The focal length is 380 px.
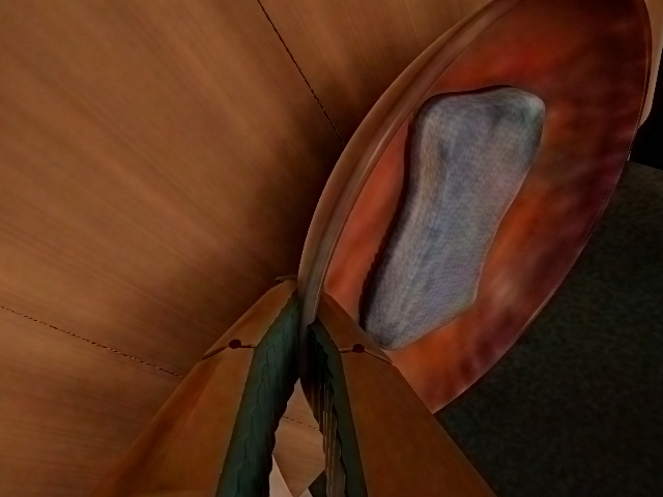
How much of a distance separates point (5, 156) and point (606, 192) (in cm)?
27.7

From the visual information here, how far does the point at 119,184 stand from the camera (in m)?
0.139

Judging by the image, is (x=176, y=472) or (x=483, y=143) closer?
(x=176, y=472)

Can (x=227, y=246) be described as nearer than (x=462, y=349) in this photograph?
Yes

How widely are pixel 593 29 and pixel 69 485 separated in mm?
318

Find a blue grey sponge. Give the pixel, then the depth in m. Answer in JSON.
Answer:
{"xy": [439, 281], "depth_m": 0.188}

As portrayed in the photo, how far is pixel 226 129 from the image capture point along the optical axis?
153 mm

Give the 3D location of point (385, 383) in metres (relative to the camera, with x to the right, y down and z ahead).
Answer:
(0.013, 0.033, 0.095)

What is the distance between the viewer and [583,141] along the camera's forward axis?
20.9 cm

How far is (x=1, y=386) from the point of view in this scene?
147mm

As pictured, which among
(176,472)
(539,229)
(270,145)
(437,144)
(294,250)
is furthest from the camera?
(539,229)

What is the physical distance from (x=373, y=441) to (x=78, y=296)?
13.3cm

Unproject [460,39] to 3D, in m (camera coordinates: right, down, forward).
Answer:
(0.032, -0.052, 0.096)

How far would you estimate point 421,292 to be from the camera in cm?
18.2

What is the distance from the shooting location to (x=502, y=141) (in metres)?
0.164

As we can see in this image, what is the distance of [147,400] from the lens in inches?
7.69

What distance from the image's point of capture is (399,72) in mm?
193

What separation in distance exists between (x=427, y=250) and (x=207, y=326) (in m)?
0.117
